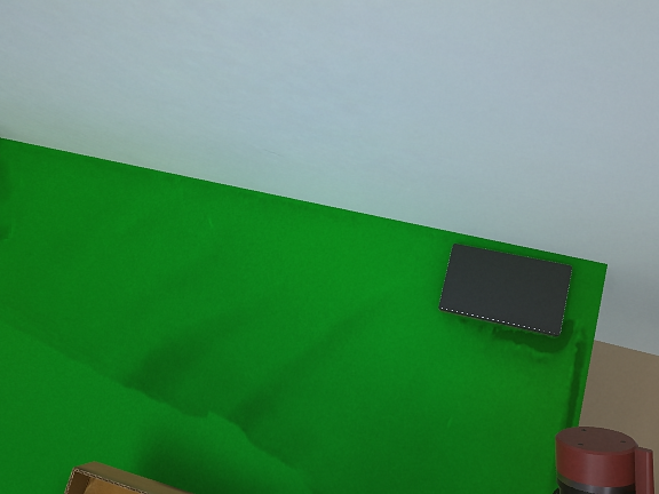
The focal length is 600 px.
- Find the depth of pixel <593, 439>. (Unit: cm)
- approx. 49.0 cm
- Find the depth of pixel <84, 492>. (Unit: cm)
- approx. 79.3 cm
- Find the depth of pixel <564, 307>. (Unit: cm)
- approx. 80.5 cm
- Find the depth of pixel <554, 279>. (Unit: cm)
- approx. 81.6 cm
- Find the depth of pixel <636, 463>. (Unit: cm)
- approx. 46.6 cm
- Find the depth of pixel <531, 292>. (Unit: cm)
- approx. 82.0 cm
